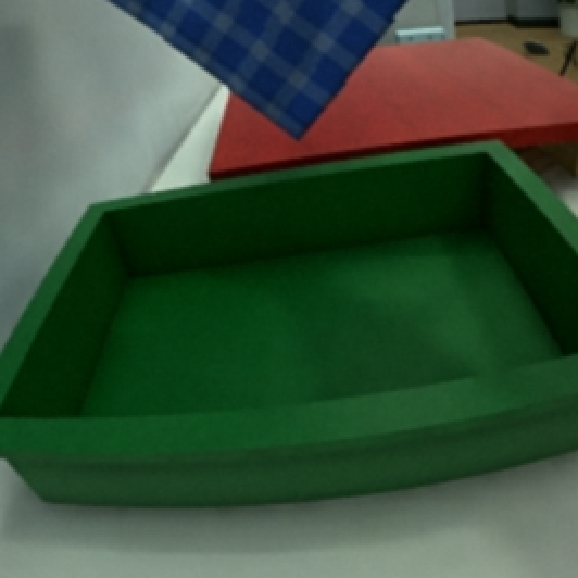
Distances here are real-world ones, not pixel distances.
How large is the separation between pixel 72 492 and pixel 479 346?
0.907 ft

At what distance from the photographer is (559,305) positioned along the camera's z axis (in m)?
0.301

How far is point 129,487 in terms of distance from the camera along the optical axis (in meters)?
0.253

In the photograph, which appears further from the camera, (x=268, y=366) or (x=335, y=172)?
(x=335, y=172)

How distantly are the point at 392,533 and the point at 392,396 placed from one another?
0.085m

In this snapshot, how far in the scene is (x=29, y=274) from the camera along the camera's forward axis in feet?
1.296

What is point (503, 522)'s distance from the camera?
22.9 cm

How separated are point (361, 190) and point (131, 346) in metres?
0.229

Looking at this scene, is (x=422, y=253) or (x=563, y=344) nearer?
(x=563, y=344)

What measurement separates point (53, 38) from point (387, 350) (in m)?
0.439

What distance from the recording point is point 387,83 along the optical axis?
59.7 centimetres

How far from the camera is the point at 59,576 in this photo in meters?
0.231

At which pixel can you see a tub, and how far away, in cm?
(240, 329), 38.0 cm

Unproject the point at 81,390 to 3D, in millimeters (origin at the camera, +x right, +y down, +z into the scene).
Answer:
(-149, 76, 335)

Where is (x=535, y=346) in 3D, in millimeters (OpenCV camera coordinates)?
(170, 42, 315)

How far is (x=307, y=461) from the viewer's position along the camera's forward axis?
9.25 inches

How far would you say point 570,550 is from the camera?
0.206 metres

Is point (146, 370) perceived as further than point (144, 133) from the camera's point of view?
No
